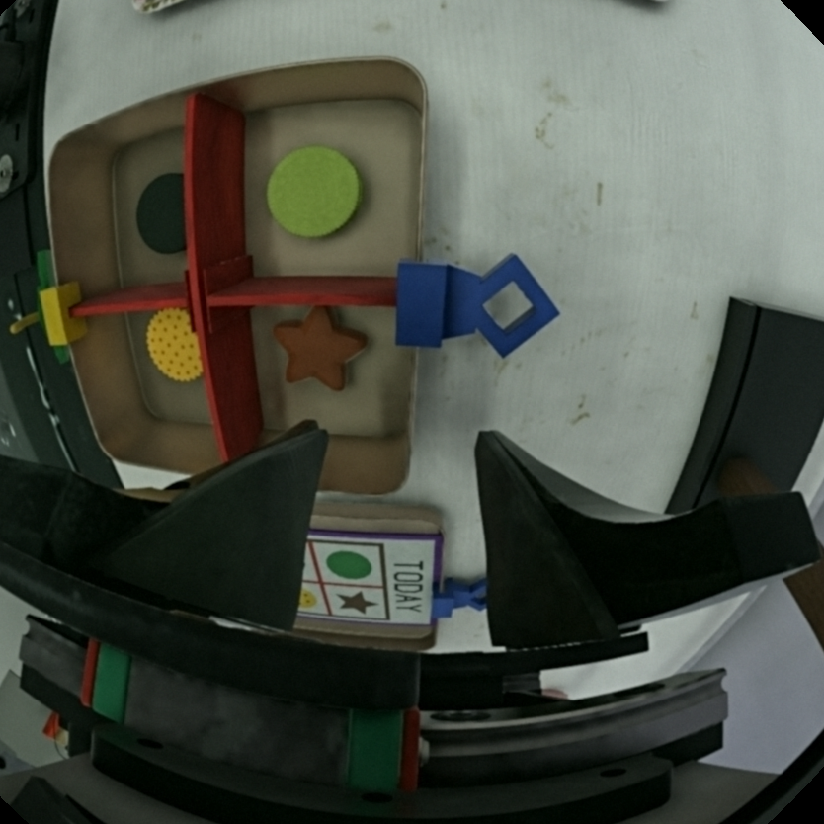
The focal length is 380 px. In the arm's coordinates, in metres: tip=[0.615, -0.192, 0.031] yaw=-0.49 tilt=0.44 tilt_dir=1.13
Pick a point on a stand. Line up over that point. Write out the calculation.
Stand: pixel (772, 351)
Going straight down, the gripper lands at: (408, 355)
Offset right in the image ≈ 0.230 m
Offset up in the image ≈ 0.034 m
Image right, in the arm's axes = (cos(yaw), sin(yaw)) = (cos(-0.49), sin(-0.49)) = (0.882, -0.471)
Image up, in the arm's axes = (-sin(yaw), cos(yaw)) = (0.471, 0.882)
Move = offset right · image right + offset up · image up = 0.230 · (0.882, -0.471) + 0.034 · (0.471, 0.882) = (0.219, -0.078) m
Target = tip + move = (0.615, -0.192) + (0.219, -0.078) = (0.834, -0.270) m
Distance to move = √(0.219² + (-0.078)²) = 0.232 m
Lined up before moving (within 0.02 m)? 0.232 ≥ 0.02, so no
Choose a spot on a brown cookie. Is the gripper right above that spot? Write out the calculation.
Brown cookie: pixel (308, 356)
Going straight down, the gripper lands at: (408, 355)
Offset right in the image ≈ -0.051 m
Offset up in the image ≈ 0.001 m
Image right, in the arm's axes = (cos(yaw), sin(yaw)) = (cos(-0.49), sin(-0.49)) = (0.882, -0.471)
Image up, in the arm's axes = (-sin(yaw), cos(yaw)) = (0.471, 0.882)
Move = offset right · image right + offset up · image up = -0.051 · (0.882, -0.471) + 0.001 · (0.471, 0.882) = (-0.045, 0.025) m
Target = tip + move = (0.615, -0.192) + (-0.045, 0.025) = (0.570, -0.167) m
Distance to move = √((-0.045)² + 0.025²) = 0.051 m
Lined up (within 0.02 m)? 0.051 ≥ 0.02, so no
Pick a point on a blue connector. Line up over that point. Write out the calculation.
Blue connector: pixel (426, 298)
Going straight down, the gripper lands at: (408, 355)
Offset right in the image ≈ 0.006 m
Offset up in the image ≈ 0.043 m
Image right, in the arm's axes = (cos(yaw), sin(yaw)) = (cos(-0.49), sin(-0.49)) = (0.882, -0.471)
Image up, in the arm's axes = (-sin(yaw), cos(yaw)) = (0.471, 0.882)
Move = offset right · image right + offset up · image up = 0.006 · (0.882, -0.471) + 0.043 · (0.471, 0.882) = (0.026, 0.035) m
Target = tip + move = (0.615, -0.192) + (0.026, 0.035) = (0.641, -0.157) m
Distance to move = √(0.026² + 0.035²) = 0.044 m
Lined up before moving (within 0.02 m)? 0.044 ≥ 0.02, so no
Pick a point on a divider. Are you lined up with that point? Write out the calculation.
Divider: pixel (218, 192)
Going straight down, the gripper lands at: (408, 355)
Offset right in the image ≈ -0.086 m
Offset up in the image ≈ 0.087 m
Image right, in the arm's axes = (cos(yaw), sin(yaw)) = (cos(-0.49), sin(-0.49)) = (0.882, -0.471)
Image up, in the arm's axes = (-sin(yaw), cos(yaw)) = (0.471, 0.882)
Move = offset right · image right + offset up · image up = -0.086 · (0.882, -0.471) + 0.087 · (0.471, 0.882) = (-0.035, 0.117) m
Target = tip + move = (0.615, -0.192) + (-0.035, 0.117) = (0.580, -0.075) m
Distance to move = √((-0.035)² + 0.117²) = 0.122 m
Lined up (within 0.02 m)? 0.122 ≥ 0.02, so no
